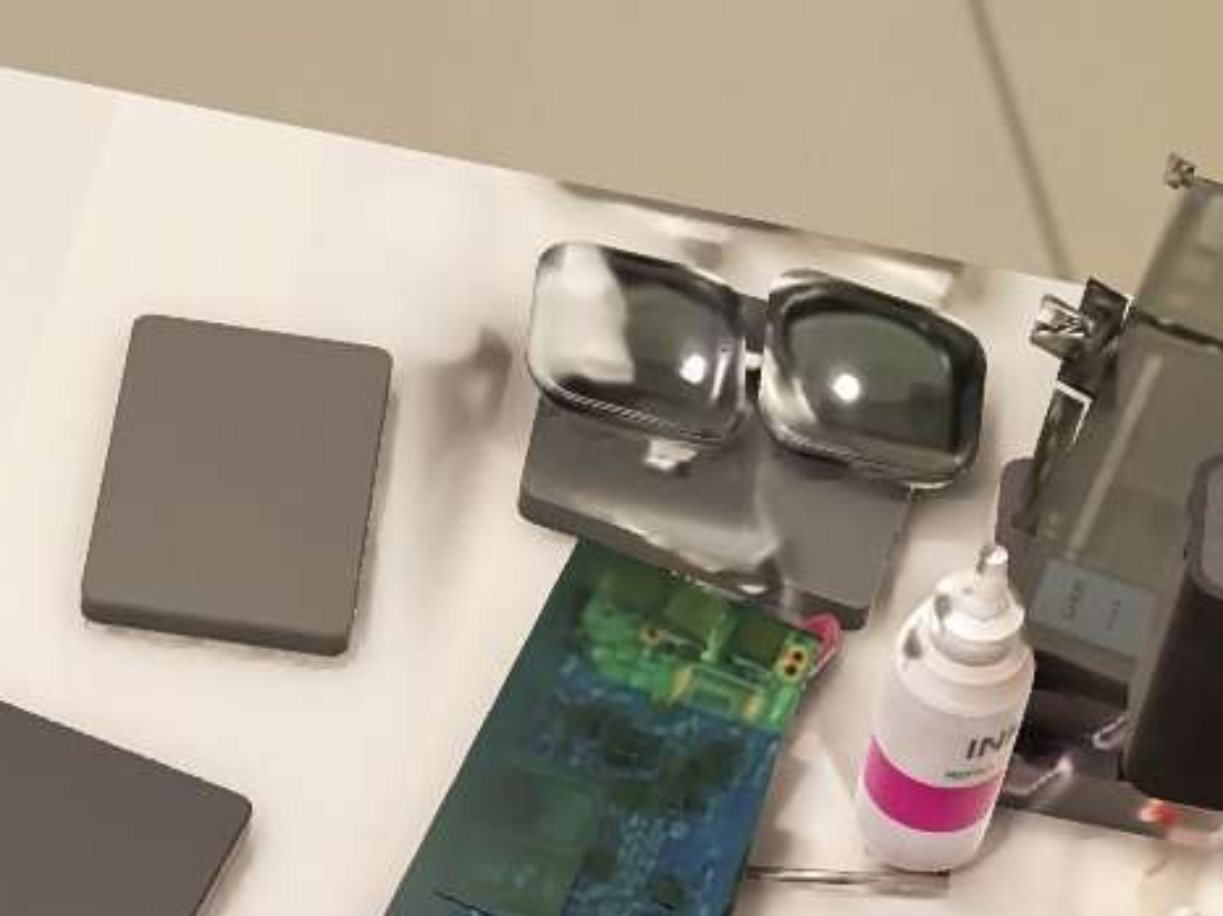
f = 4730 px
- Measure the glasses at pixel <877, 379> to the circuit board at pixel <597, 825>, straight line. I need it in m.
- Going straight from the glasses at pixel <877, 379> to the circuit board at pixel <597, 825> covers 0.20 m.
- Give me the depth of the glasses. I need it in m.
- Relative to the camera, the glasses sit at a depth of 1.45 m.
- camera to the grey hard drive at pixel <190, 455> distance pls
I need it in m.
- By my estimate, the grey hard drive at pixel <190, 455> is 1.42 m from the camera.
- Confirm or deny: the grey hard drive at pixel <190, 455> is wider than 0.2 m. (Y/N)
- N
